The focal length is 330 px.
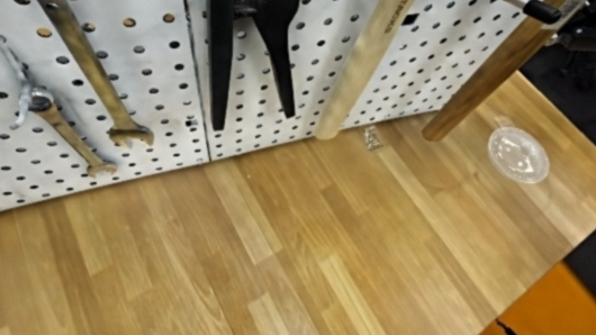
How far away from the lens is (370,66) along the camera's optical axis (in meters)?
0.275

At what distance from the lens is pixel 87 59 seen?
0.592 ft

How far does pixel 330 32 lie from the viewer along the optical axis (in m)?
0.284

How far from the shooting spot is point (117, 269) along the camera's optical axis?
369 millimetres

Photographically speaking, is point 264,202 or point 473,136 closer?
point 264,202

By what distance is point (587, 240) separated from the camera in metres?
1.376

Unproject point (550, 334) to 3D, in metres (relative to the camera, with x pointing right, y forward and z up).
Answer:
(0.834, 1.208, -0.548)

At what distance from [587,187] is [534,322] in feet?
2.990

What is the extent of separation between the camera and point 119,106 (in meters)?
0.229

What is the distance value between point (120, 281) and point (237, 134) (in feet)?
0.683

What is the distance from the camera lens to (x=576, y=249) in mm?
1352

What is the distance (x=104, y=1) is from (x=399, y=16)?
194 millimetres

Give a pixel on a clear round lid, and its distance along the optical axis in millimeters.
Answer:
(526, 156), 504 millimeters

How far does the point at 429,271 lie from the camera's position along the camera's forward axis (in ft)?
1.426

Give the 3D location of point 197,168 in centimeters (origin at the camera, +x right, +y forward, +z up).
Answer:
(-13.4, 42.8, 0.1)

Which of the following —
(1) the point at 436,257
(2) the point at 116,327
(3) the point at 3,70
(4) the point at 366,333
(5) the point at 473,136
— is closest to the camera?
(3) the point at 3,70

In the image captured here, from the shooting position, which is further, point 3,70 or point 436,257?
point 436,257

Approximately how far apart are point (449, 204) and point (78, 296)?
46.9 centimetres
